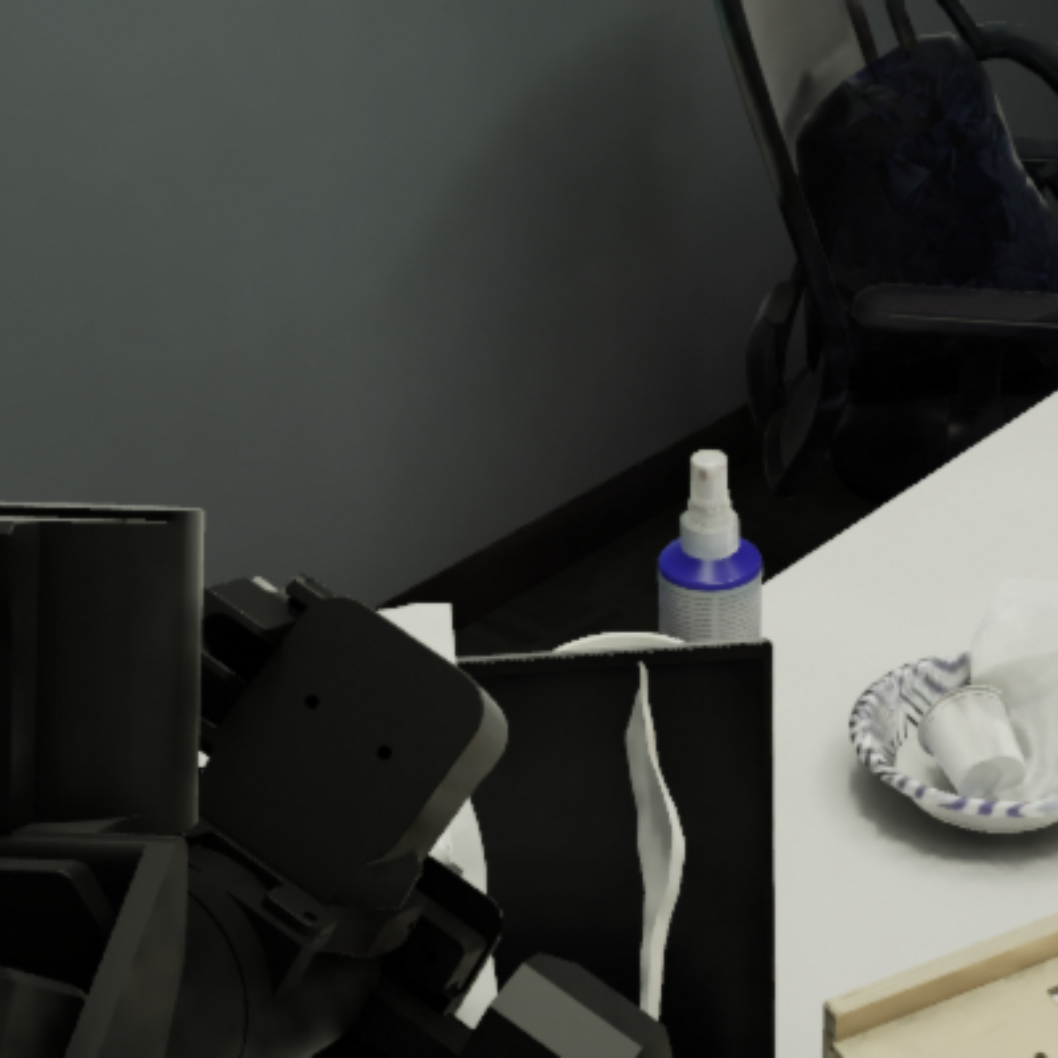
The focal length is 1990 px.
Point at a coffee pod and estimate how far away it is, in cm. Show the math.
Pixel: (977, 739)
Opposite edges: (941, 696), (1014, 785)
Apparent size = sqrt((1014 - 941)^2 + (785 - 696)^2) = 115 px
Physical size ≈ 5.8 cm
Distance = focal length * physical size / apparent size = 1990 * 5.8 / 115 = 100.4 cm
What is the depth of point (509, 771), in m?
0.712
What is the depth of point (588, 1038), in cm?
44.5
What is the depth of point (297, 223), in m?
2.127
